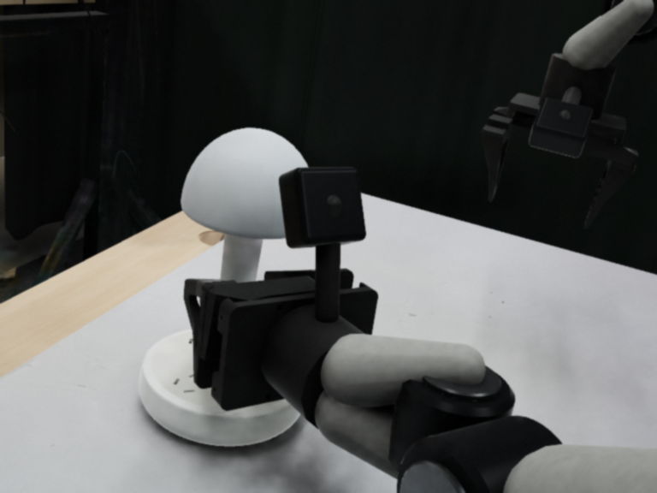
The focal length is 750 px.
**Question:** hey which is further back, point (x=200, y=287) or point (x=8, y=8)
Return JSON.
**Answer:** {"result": "point (x=8, y=8)"}

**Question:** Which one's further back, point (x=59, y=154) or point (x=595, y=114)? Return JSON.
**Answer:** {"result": "point (x=59, y=154)"}

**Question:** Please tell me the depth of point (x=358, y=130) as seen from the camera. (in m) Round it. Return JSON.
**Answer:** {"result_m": 1.9}

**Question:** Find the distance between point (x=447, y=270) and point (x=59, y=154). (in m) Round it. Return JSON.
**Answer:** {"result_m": 1.5}

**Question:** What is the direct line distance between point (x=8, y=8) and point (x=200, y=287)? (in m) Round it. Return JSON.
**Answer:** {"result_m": 1.6}

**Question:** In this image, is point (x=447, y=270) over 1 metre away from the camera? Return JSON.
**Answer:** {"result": false}

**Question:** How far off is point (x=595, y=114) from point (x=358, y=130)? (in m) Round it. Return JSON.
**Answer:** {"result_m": 1.3}

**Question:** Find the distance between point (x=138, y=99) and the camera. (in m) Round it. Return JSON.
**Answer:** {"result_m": 1.8}

